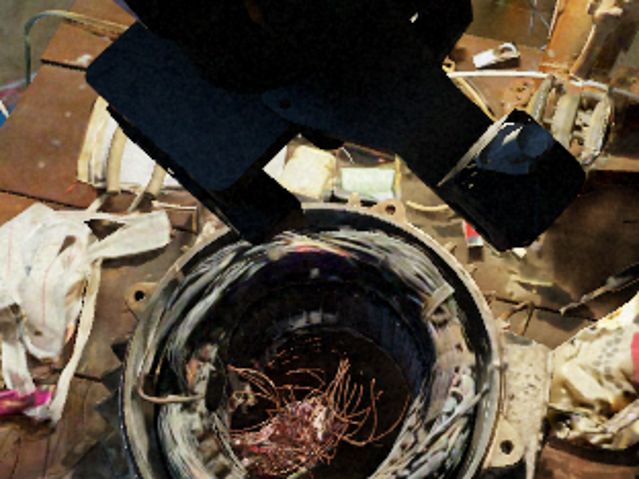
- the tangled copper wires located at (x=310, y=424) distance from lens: 53.6 centimetres.
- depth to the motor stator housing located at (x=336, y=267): 53.9 centimetres.
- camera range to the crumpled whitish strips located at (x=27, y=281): 67.1 centimetres.
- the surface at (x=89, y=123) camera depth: 79.1 centimetres.
